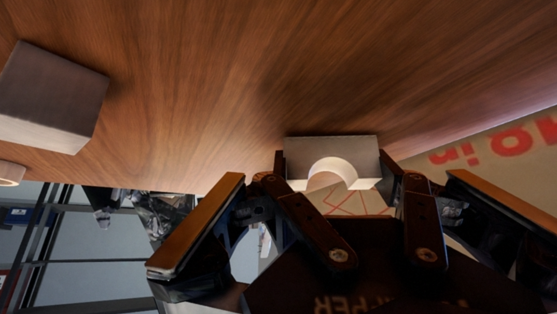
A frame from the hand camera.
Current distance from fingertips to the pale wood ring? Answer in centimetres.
27.0 centimeters

